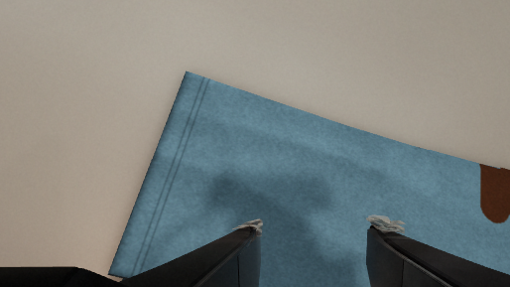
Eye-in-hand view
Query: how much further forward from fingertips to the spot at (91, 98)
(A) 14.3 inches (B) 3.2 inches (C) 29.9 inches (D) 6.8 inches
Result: D
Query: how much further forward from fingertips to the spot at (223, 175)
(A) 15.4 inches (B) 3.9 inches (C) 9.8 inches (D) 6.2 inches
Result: D
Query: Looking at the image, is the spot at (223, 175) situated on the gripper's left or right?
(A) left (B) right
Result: A
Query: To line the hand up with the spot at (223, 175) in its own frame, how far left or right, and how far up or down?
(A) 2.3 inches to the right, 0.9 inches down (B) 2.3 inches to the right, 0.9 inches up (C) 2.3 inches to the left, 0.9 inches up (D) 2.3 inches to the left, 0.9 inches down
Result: D
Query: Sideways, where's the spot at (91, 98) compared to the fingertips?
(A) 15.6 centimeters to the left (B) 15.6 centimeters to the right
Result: A
